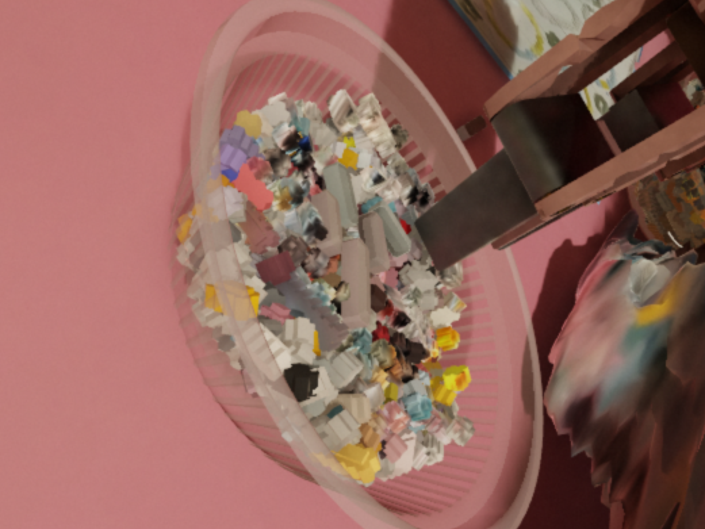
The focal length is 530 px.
Of the point at (563, 425) and the point at (307, 305), the lower depth value goes to the point at (307, 305).
In camera coordinates, the point at (554, 26) has a depth of 38.8 centimetres.
The point at (374, 382) has a depth from the camera of 14.8 centimetres.
The camera sees the point at (563, 333) at a depth of 25.8 centimetres.
Comparing the point at (395, 142) with the point at (371, 466), the nearer to the camera is the point at (371, 466).
The distance of the point at (374, 382) from the point at (563, 425) is about 12.9 centimetres.
